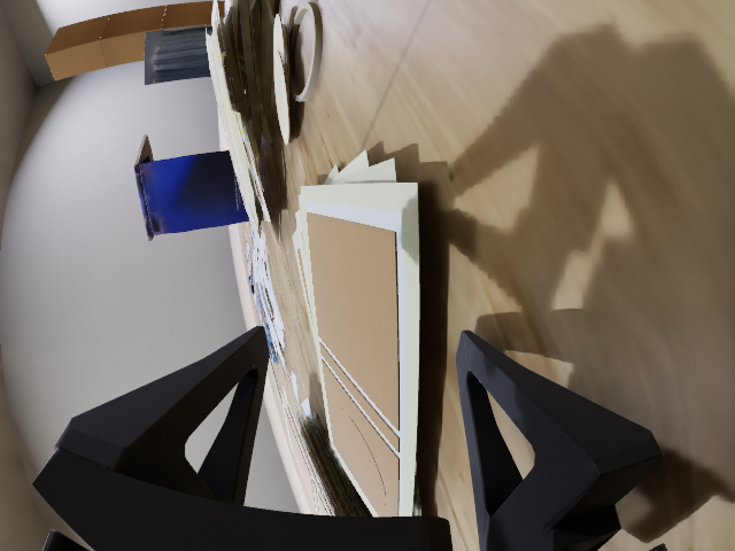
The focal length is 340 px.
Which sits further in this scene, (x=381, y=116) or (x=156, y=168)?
(x=156, y=168)

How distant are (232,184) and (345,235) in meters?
0.660

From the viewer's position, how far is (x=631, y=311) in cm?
6.2

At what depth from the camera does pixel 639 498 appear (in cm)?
5.6

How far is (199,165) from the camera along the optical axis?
0.668 metres

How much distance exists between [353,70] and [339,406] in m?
0.239

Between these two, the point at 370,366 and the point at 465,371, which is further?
the point at 370,366

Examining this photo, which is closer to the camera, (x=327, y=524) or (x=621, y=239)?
(x=327, y=524)

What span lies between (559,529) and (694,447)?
0.039 meters

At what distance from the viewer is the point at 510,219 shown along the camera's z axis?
9.4 centimetres

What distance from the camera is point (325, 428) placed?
40.6cm

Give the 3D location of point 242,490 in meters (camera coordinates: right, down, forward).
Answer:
(-0.039, 0.067, 0.086)

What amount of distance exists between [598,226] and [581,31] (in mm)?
49

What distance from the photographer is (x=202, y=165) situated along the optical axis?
26.47 inches

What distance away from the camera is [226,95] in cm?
31.0

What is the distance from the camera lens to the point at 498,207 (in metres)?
0.098

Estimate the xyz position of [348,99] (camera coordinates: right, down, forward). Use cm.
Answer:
(-1.1, -10.4, 18.0)
